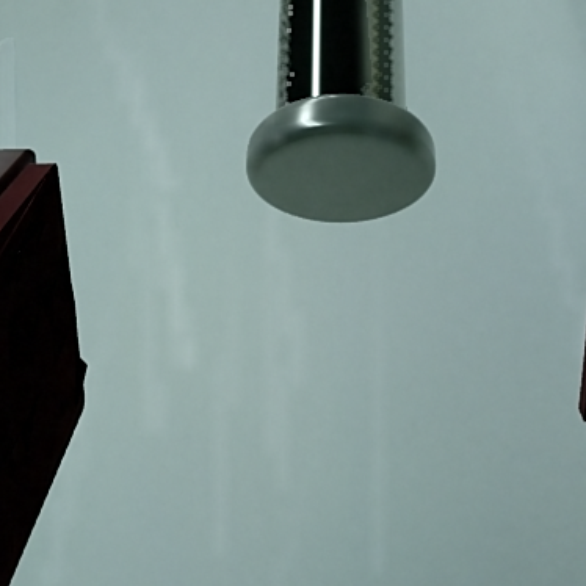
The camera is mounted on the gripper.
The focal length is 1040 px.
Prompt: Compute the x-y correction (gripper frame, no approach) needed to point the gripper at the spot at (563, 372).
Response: right: 8 centimeters; down: 13 centimeters

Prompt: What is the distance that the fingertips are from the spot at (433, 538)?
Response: approximately 28 centimeters

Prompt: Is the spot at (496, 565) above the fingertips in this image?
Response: no

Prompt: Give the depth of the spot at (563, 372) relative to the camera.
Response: approximately 33 centimeters

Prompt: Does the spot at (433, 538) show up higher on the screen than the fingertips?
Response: no

